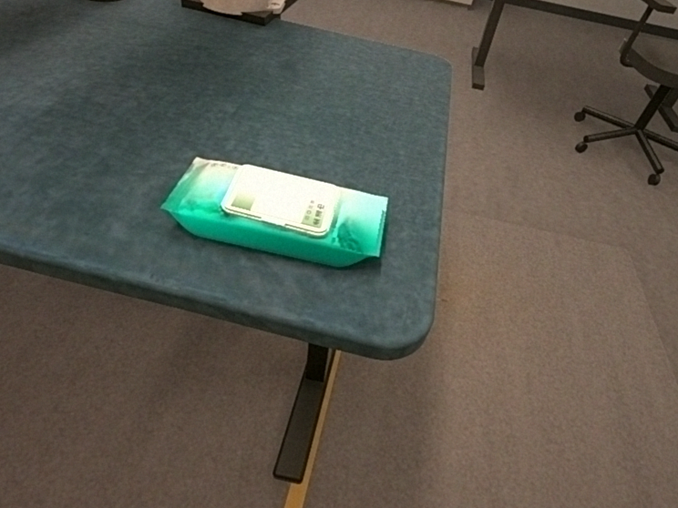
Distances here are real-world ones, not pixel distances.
As the crow flies, the spot at (262,201) to the spot at (180,168) is 15.2 cm.
The depth of the spot at (355,248) is 41.9 cm.
The spot at (162,267) sits 42.2 cm from the camera.
Measured from the camera, the closer of the spot at (180,168) and the spot at (262,201) is the spot at (262,201).
Of the spot at (45,35) and the spot at (392,275), the shallower in depth is the spot at (392,275).
Straight-line distance, the spot at (392,275) to the spot at (45,35): 69.6 cm.
The estimated depth of the spot at (32,110) from the camera is 58.0 cm.
